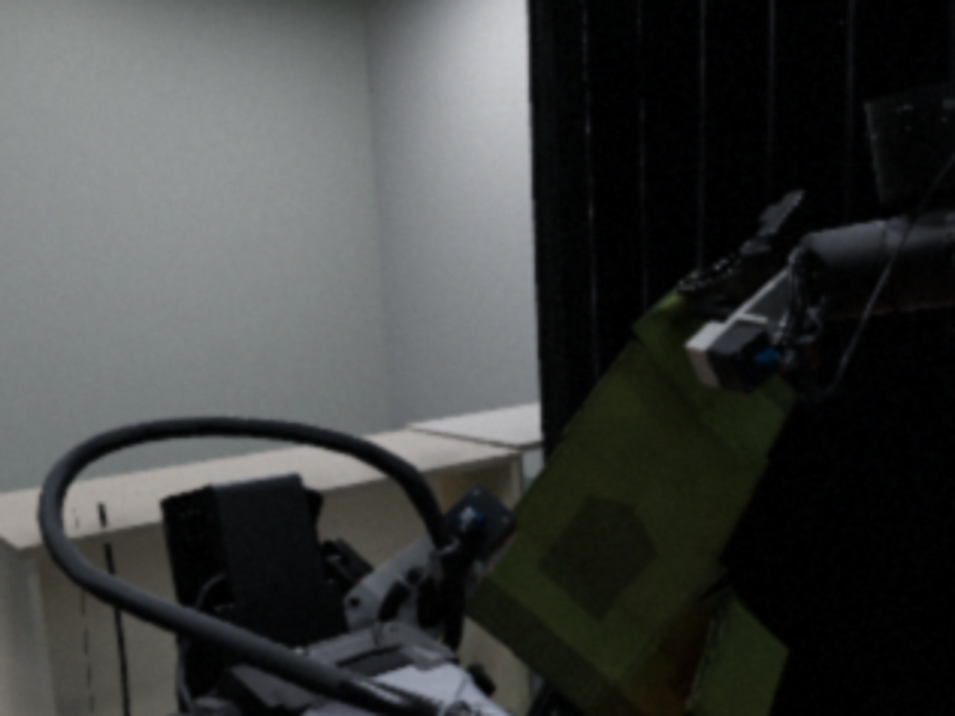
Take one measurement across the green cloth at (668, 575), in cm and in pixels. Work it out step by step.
Physical size ~ 29.6 cm
Opposite edges: (580, 709), (793, 389)
Size in the image = sqrt((793 - 580)**2 + (709 - 389)**2) = 384 px
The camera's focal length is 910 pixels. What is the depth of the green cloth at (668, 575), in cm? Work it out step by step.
Depth = focal length * physical size / size in the image = 910 * 29.6 / 384 = 70.1 cm
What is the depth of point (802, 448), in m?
2.123
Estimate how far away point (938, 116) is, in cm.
50.5
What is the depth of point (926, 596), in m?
1.936
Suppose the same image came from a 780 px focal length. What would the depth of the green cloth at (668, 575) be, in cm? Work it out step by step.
Depth = focal length * physical size / size in the image = 780 * 29.6 / 384 = 60.1 cm
